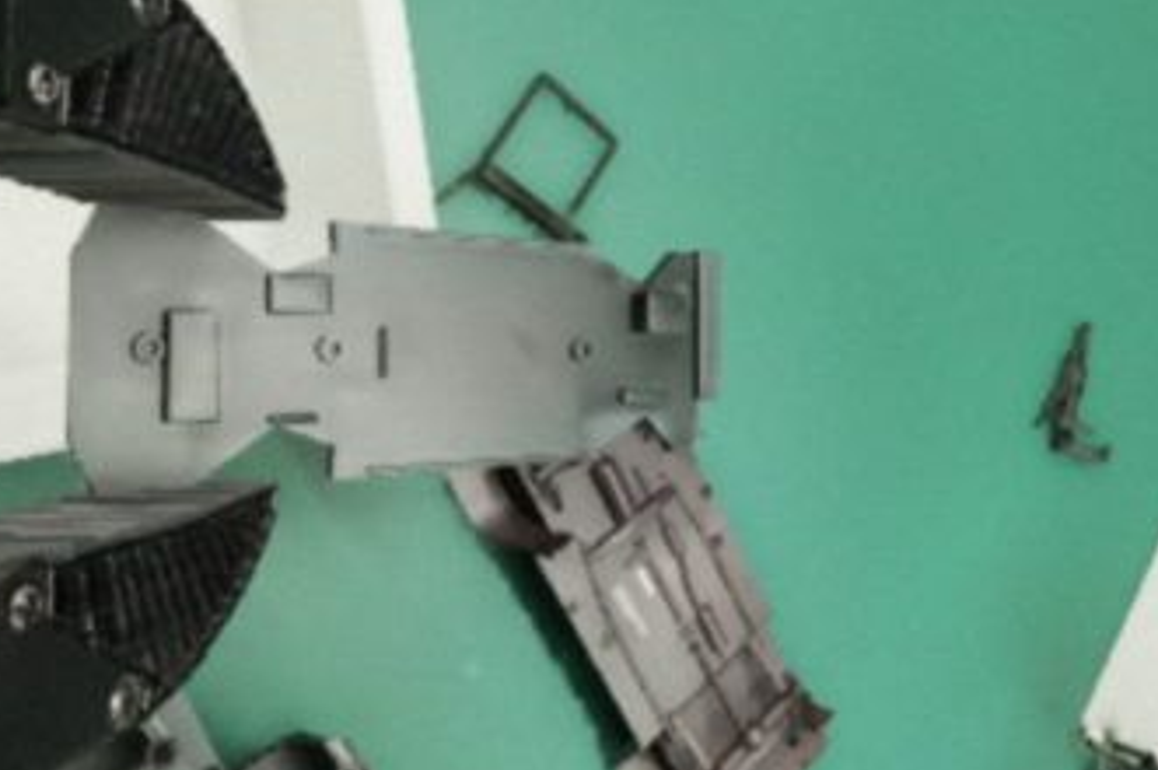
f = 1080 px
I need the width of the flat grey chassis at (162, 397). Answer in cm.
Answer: 5
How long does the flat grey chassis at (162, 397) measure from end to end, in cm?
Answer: 13
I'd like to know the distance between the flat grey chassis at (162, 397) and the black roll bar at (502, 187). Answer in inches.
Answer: 7
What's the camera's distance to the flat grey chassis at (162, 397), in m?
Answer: 0.17
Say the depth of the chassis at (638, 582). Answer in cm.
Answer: 36
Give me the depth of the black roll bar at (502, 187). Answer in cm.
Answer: 35
